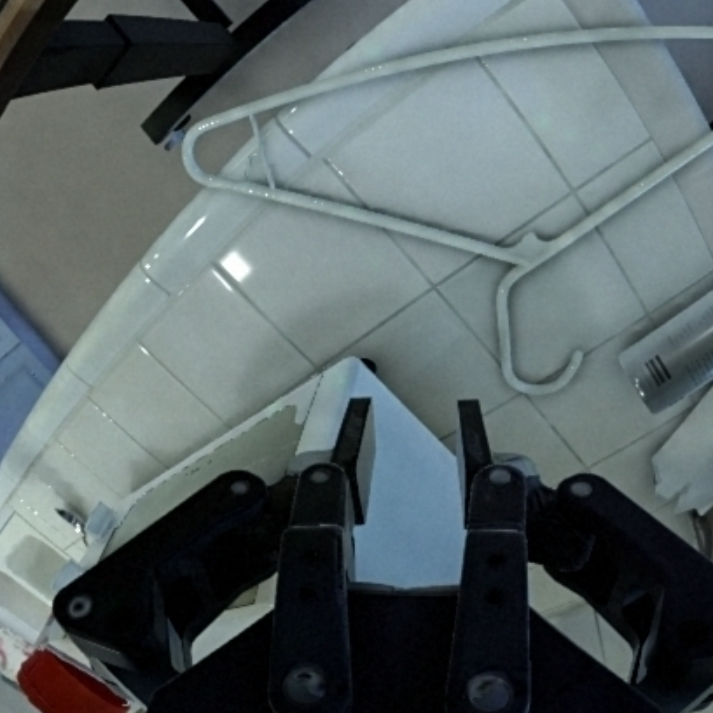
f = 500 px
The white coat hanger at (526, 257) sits 296 mm from the camera.
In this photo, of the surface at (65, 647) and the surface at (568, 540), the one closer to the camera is the surface at (568, 540).
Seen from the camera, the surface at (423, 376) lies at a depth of 367 mm.
